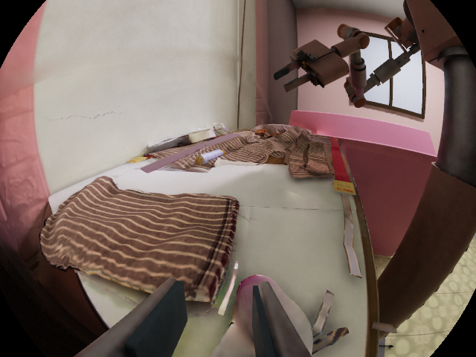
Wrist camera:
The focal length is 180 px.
Operator: sideways move needed to align with the clear purple ruler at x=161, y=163?
Robot: That's 13.2 centimeters to the left.
Operator: How far across, left or right, is the brown striped fabric strip at x=299, y=159 from the jaws?
Robot: Approximately 13.4 centimeters to the right.
Operator: Relative to the gripper's current aim, how far over and up or down is the long red strip at x=341, y=180?
Robot: 17.1 centimeters to the right and 7.4 centimeters up in the gripper's frame.
Operator: Compute the lateral displacement of the narrow paper strip at x=355, y=269 from the center of the fingertips.
Robot: About 8.8 centimeters to the right.
